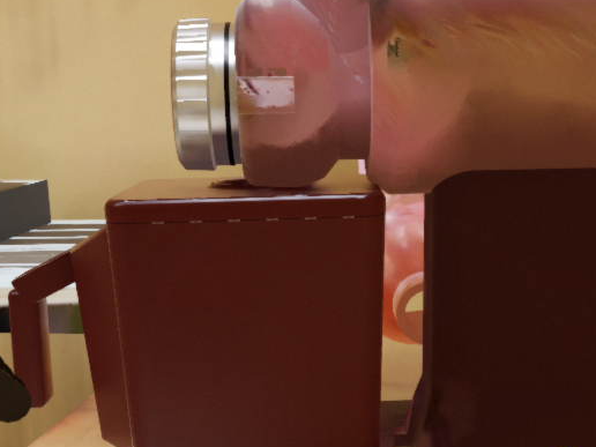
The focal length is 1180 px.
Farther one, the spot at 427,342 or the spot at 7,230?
the spot at 7,230

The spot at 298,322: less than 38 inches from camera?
yes

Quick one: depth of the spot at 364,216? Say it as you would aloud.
seventeen inches

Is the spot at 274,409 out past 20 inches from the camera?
no

